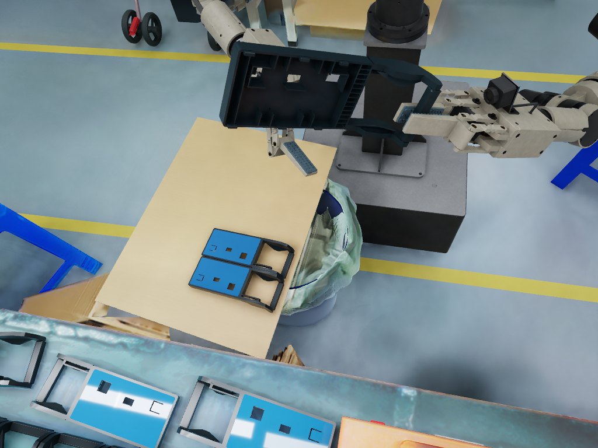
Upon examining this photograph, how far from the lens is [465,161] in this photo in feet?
4.168

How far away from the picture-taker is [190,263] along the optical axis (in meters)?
1.011

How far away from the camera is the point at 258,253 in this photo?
973mm

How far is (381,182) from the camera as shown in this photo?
1262mm

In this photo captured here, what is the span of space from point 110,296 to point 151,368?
1.341 feet

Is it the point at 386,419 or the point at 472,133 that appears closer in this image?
the point at 472,133

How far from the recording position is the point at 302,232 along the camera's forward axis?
1023mm

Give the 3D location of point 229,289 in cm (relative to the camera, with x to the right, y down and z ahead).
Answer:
(-15.4, 14.5, 97.2)

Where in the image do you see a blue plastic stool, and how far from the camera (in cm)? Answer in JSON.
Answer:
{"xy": [87, 262], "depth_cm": 149.4}

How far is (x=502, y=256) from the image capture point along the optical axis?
1.431 meters

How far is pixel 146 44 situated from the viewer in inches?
83.47

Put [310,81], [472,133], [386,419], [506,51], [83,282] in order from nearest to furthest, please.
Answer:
[310,81]
[472,133]
[386,419]
[83,282]
[506,51]

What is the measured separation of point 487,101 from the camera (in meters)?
0.468

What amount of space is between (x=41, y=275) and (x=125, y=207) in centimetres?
37.3

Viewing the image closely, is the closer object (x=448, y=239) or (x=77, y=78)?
(x=448, y=239)

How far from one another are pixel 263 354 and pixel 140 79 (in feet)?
5.211

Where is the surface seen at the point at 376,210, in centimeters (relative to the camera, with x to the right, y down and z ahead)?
(22.2, -3.9, 124.5)

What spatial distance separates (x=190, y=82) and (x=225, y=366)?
1619mm
